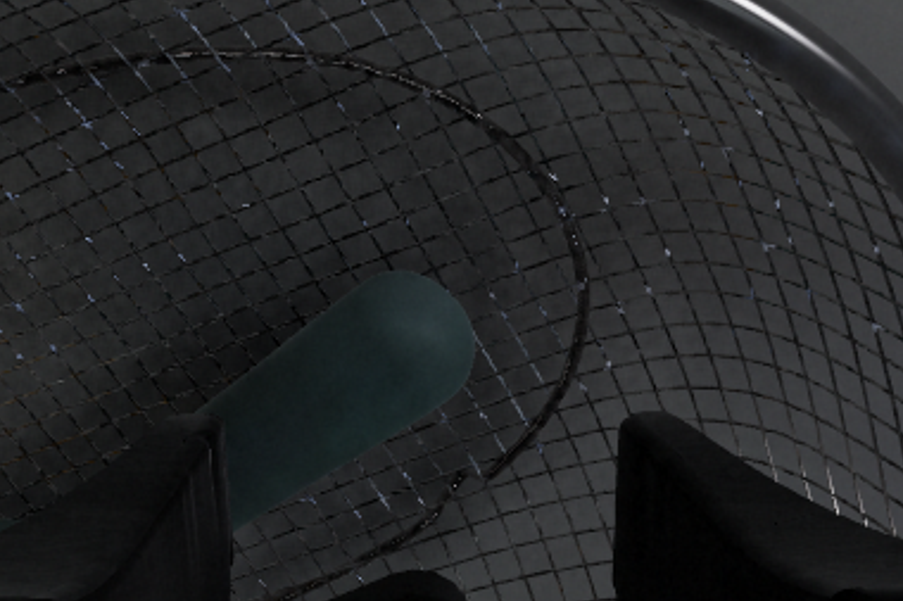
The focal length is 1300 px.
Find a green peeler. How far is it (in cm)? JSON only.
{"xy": [381, 340], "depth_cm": 20.2}
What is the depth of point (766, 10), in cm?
13.3
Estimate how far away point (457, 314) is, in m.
0.208
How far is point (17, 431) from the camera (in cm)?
25.3
